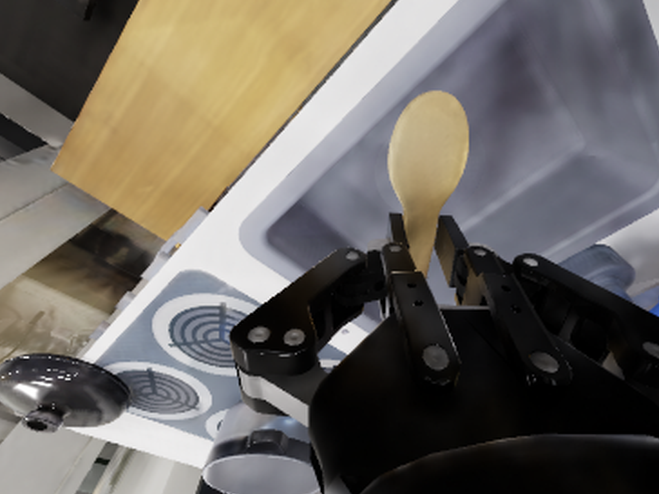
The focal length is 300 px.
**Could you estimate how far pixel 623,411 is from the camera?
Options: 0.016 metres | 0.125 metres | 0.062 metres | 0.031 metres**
0.062 metres

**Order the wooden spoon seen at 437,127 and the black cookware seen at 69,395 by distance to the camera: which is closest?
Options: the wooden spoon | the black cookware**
the wooden spoon

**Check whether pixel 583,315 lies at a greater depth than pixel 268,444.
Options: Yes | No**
No

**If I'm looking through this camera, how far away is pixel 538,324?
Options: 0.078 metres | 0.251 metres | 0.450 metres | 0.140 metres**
0.078 metres

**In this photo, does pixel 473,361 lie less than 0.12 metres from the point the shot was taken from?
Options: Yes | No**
Yes

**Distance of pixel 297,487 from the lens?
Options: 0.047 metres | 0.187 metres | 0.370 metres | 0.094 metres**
0.370 metres

